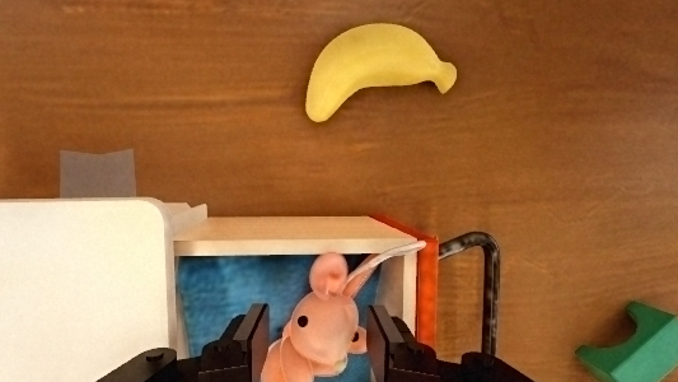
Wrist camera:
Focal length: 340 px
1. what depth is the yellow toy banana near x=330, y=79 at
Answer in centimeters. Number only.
20.0
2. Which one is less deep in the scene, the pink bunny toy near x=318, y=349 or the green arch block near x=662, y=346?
pink bunny toy
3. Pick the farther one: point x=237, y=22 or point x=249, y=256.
point x=237, y=22
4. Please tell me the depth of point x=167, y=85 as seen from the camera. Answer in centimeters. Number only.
20.8
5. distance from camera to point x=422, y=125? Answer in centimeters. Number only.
23.7
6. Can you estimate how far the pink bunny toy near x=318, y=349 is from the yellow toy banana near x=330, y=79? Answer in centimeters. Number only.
14.4
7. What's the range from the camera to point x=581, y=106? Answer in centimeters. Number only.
25.7
